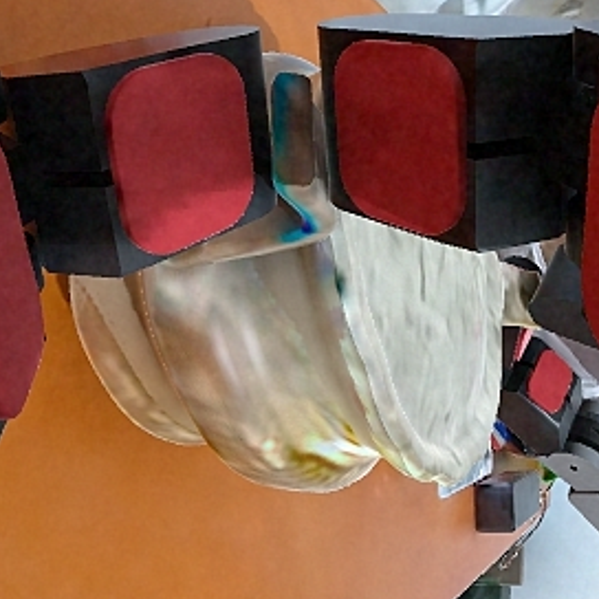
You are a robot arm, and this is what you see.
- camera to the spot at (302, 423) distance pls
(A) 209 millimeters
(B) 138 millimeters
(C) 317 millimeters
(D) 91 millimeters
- A
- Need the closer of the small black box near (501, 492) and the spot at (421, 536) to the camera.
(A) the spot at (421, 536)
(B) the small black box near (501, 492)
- A
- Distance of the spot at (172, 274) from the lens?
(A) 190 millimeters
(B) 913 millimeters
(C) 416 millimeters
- A
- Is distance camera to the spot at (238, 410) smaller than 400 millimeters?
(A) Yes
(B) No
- A
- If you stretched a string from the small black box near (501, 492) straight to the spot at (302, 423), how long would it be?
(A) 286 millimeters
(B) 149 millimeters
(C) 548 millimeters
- C
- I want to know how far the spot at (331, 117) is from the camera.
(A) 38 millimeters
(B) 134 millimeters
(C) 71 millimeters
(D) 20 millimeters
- B
